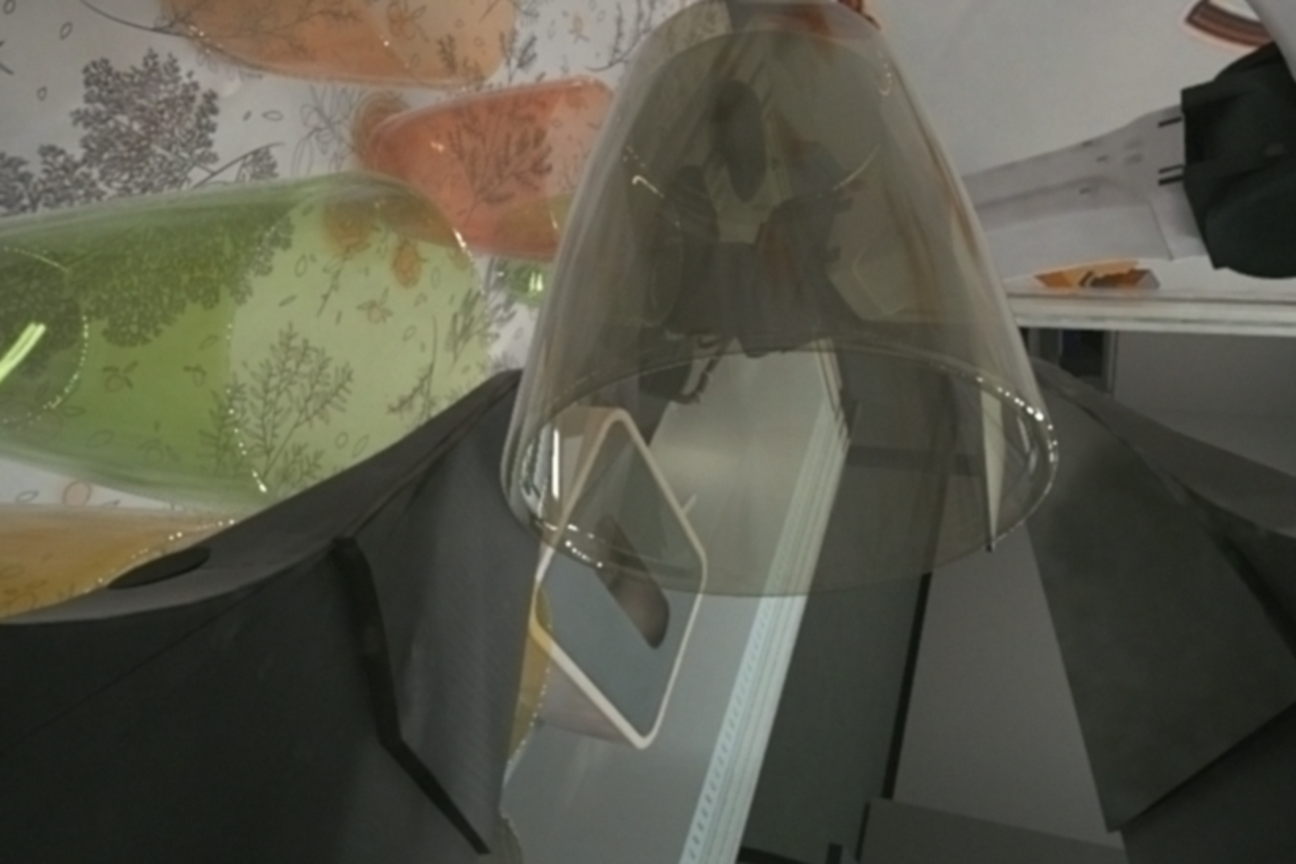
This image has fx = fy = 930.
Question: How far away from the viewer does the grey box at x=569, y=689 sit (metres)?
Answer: 0.466 metres

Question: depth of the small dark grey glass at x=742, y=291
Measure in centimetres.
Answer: 10.2 centimetres

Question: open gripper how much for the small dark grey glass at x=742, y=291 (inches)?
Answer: 2.5 inches

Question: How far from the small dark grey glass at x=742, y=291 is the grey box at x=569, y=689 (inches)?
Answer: 16.4 inches

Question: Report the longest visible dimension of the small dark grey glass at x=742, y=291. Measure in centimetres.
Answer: 9.4 centimetres

